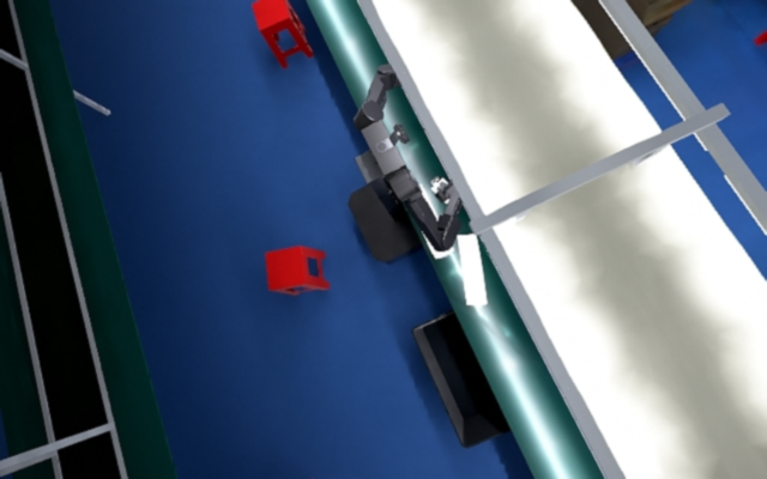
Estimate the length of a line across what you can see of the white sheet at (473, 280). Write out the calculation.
Physical span: about 40.3 cm
Edges: (467, 234), (477, 305)
Span in pixels = sqrt((477 - 467)^2 + (305 - 234)^2) = 72 px
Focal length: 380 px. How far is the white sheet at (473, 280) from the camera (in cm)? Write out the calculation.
Distance from the camera = focal length * physical span / span in pixels = 380 * 40.3 / 72 = 212.7 cm
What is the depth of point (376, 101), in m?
1.898
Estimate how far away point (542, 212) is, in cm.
131.2
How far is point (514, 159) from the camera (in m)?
1.360
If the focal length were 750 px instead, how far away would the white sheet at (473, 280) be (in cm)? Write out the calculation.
Distance from the camera = focal length * physical span / span in pixels = 750 * 40.3 / 72 = 419.8 cm
